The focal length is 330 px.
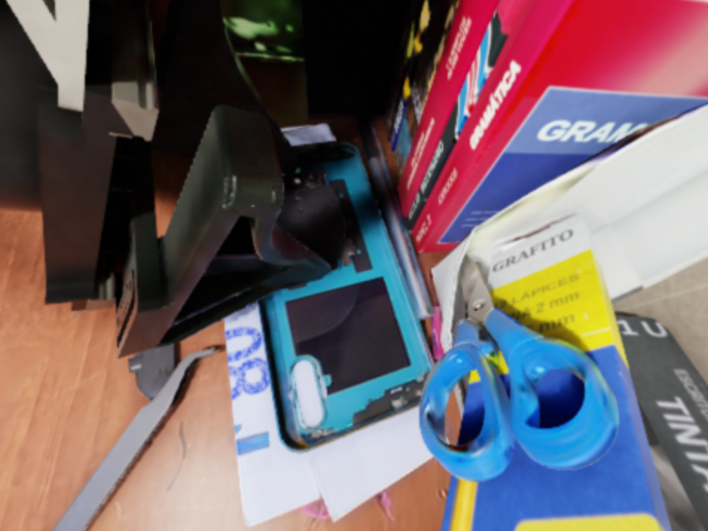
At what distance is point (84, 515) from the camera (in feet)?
0.482

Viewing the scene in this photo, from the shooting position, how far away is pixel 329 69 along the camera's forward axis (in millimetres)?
193

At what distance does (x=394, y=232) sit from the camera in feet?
0.633

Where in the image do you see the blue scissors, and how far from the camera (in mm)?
(479, 455), 82 mm

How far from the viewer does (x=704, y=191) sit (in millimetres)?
115

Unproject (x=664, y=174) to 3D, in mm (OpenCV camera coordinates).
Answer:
(129, -38, 116)

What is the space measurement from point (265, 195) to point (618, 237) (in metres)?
0.187

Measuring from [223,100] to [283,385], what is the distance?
132mm

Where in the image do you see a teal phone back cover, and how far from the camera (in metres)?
(377, 330), 0.176 metres

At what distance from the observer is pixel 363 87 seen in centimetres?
20.6

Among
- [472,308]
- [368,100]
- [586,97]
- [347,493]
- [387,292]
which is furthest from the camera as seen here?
[368,100]

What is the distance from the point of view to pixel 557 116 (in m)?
0.093

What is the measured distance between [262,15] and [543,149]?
21.5 centimetres

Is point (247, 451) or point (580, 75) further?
point (247, 451)

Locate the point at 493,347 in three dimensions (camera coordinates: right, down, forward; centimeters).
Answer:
(4.8, 2.7, 10.9)

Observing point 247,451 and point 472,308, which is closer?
point 472,308

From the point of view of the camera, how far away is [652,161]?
0.353 ft

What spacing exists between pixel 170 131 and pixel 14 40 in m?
0.087

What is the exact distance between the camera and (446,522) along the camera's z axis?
0.089 meters
